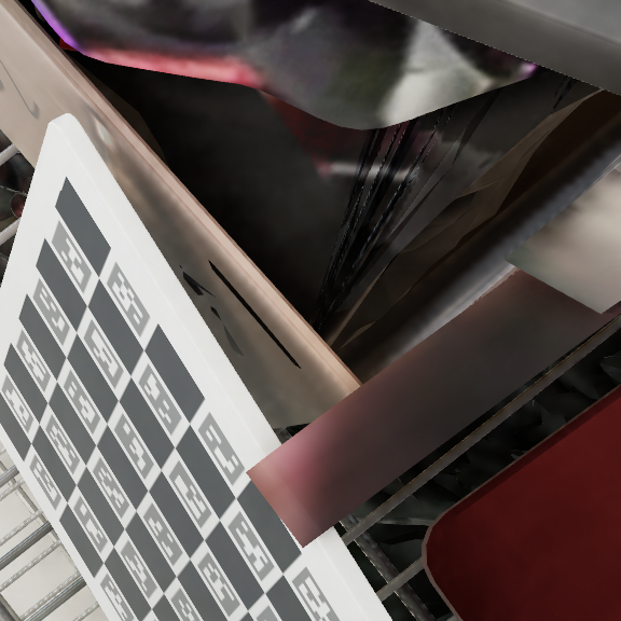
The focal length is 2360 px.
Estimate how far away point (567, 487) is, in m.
0.58
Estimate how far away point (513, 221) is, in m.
0.66
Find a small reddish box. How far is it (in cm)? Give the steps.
Pixel: (360, 429)
Opposite edges: (407, 352), (463, 428)
Size in the image = √((463 − 407)² + (428 − 352)²) = 94 px
Physical size ≈ 2.0 cm
Depth = focal length × physical size ÷ size in the image = 2360 × 2.0 ÷ 94 = 50.2 cm
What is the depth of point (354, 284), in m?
0.57
